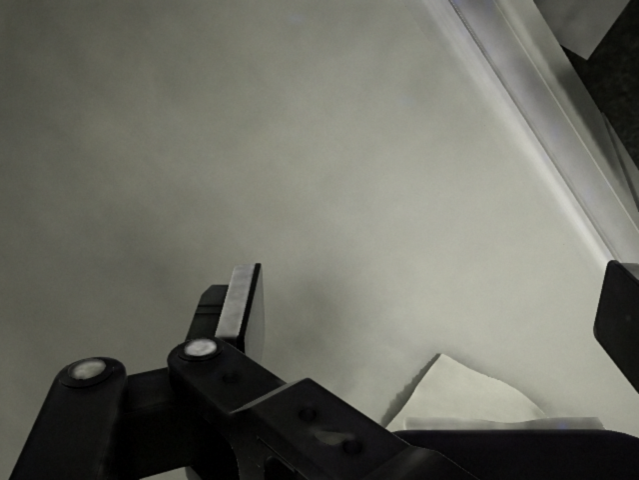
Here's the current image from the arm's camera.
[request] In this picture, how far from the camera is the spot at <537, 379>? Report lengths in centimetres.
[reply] 32.3 cm
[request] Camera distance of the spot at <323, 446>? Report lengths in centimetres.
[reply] 8.1 cm
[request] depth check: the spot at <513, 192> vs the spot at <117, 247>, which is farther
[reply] The spot at <117, 247>
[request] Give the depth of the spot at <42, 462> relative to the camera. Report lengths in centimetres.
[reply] 8.5 cm
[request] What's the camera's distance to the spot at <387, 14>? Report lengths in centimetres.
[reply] 25.8 cm
